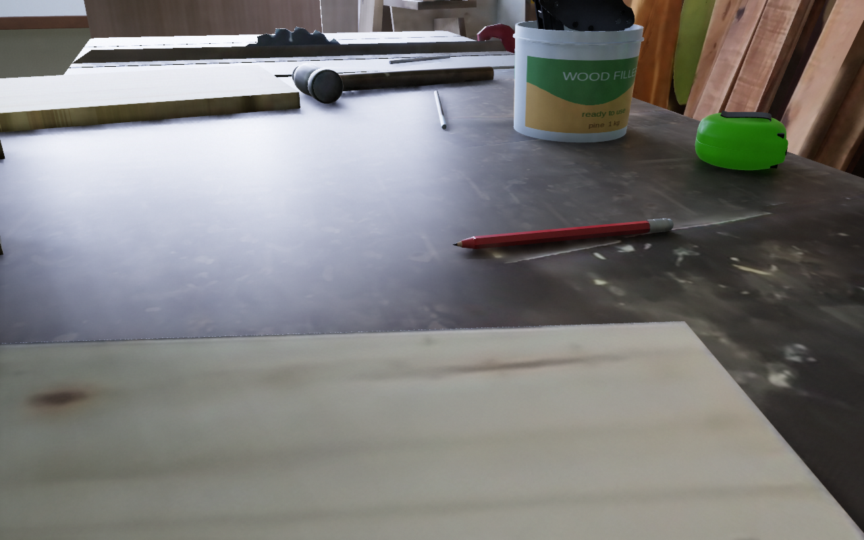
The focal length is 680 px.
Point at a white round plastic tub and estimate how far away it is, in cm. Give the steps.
Location: (572, 102)
Endpoints: (514, 80), (633, 84)
Apparent size = √((633 − 514)² + (84 − 80)²) = 119 px
Real size ≈ 10.1 cm
Distance from the camera = focal length × real size ÷ apparent size = 680 × 10.1 ÷ 119 = 57.7 cm
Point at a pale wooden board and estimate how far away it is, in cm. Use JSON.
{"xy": [84, 94], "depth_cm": 67.5}
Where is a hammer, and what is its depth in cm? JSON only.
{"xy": [312, 75], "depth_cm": 71.0}
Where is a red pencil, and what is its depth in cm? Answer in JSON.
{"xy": [632, 226], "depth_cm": 38.2}
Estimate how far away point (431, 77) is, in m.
0.822
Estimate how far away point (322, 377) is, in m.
0.224
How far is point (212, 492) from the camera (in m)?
0.176
